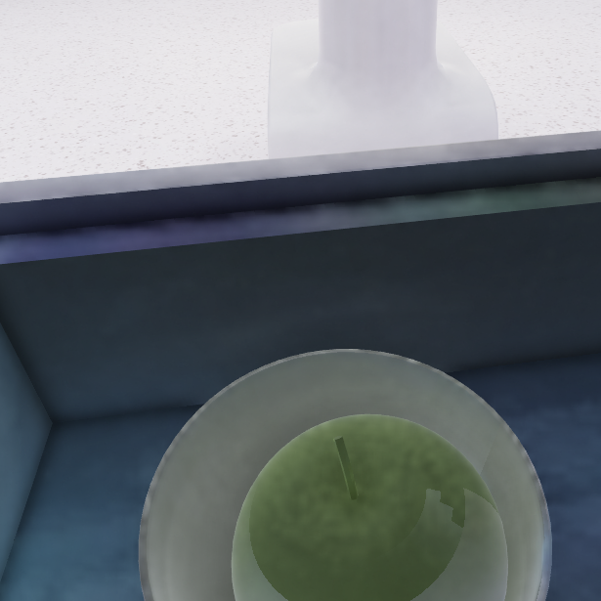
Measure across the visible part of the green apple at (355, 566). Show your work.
Physical span: about 6.8 cm
Endpoints: (231, 566), (508, 566)
Span in the image = 508 - 231 = 277 px
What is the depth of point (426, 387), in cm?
18.4
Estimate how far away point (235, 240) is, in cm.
19.8
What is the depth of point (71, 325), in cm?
21.0
